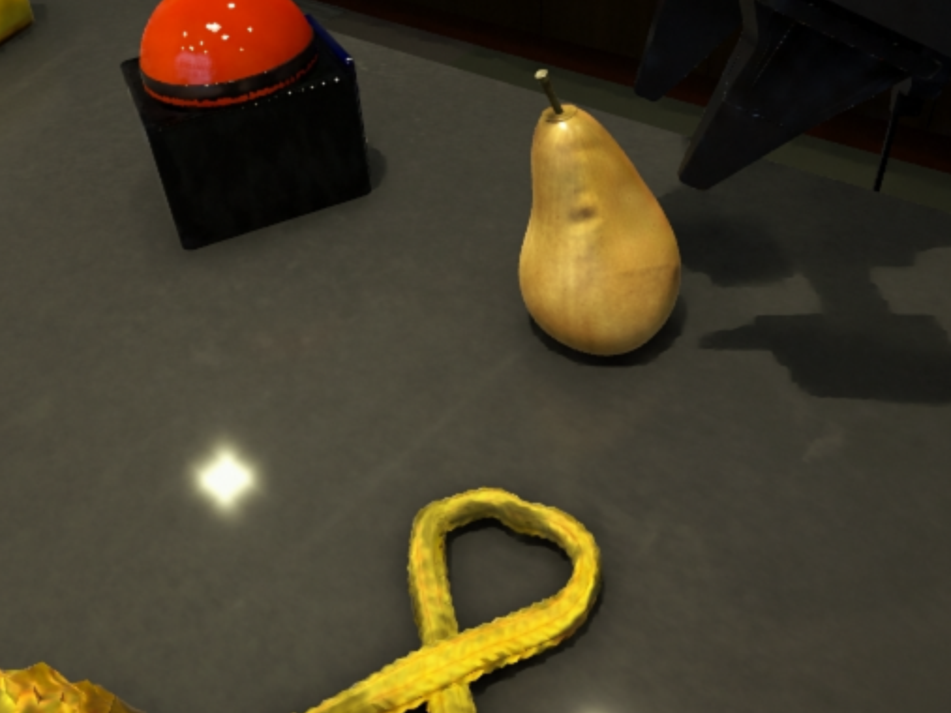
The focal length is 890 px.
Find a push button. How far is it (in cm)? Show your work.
Pixel: (299, 141)
Edges: (141, 131), (354, 63)
Size in the image = √((354 − 141)² + (131 − 63)²) = 224 px
True size ≈ 11.1 cm
Distance = focal length × true size / size in the image = 890 × 11.1 / 224 = 44.1 cm
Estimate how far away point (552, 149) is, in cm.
33.4
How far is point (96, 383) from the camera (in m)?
0.389
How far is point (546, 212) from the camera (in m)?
0.344
